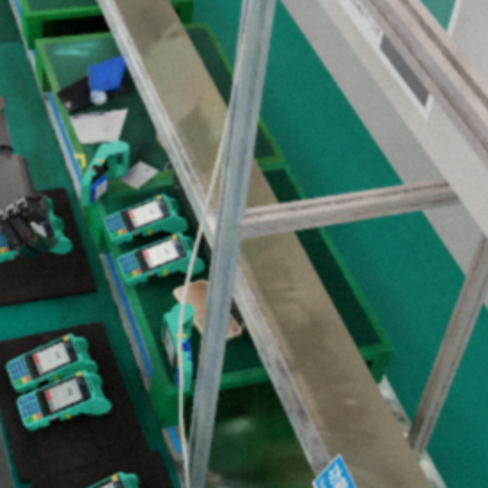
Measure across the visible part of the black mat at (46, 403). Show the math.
True size ≈ 25.3 cm
Edges: (2, 415), (124, 382)
Size in pixels = √((124 − 2)² + (415 − 382)²) = 126 px
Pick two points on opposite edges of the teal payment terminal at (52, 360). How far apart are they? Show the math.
True size ≈ 16.8 cm
Edges: (9, 372), (86, 352)
Size in pixels = √((86 − 9)² + (372 − 352)²) = 80 px
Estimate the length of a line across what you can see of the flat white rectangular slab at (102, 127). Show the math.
True size ≈ 11.4 cm
Edges: (76, 132), (122, 125)
Size in pixels = √((122 − 76)² + (132 − 125)²) = 47 px
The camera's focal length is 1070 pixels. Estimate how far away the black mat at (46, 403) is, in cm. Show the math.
Depth = focal length × true size ÷ size in pixels = 1070 × 25.3 ÷ 126 = 214.8 cm
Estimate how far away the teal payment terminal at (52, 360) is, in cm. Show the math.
Depth = focal length × true size ÷ size in pixels = 1070 × 16.8 ÷ 80 = 224.7 cm
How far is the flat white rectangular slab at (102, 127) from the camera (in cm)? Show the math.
Depth = focal length × true size ÷ size in pixels = 1070 × 11.4 ÷ 47 = 259.5 cm
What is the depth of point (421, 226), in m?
2.60
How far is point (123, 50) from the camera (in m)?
2.73
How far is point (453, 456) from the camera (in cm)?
212.1
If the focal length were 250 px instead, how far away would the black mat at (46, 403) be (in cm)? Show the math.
Depth = focal length × true size ÷ size in pixels = 250 × 25.3 ÷ 126 = 50.2 cm
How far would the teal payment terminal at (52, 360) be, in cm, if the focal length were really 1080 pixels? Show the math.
Depth = focal length × true size ÷ size in pixels = 1080 × 16.8 ÷ 80 = 226.8 cm
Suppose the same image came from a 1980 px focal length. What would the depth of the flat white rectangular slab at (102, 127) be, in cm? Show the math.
Depth = focal length × true size ÷ size in pixels = 1980 × 11.4 ÷ 47 = 480.3 cm
